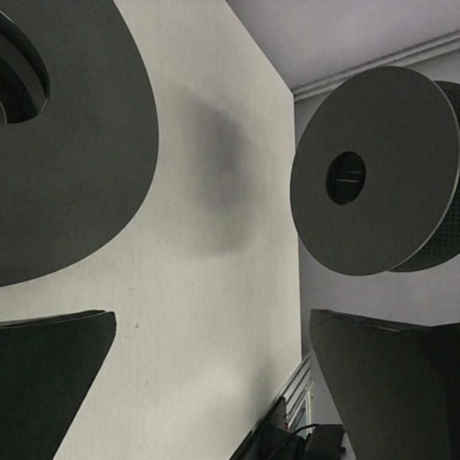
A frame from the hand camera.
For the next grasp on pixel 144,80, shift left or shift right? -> From what I can see, left.
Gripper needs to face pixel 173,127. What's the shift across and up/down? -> 0.059 meters left and 0.027 meters up to line up with pixel 173,127.
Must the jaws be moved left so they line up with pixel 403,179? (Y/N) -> N
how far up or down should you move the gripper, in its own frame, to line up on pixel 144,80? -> The gripper's vertical error to pixel 144,80, expressed in its own frame, is 0.078 meters up.
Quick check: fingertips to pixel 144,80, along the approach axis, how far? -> I'd say 0.135 meters.
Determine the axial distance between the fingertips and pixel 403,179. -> 0.116 meters along the approach axis.
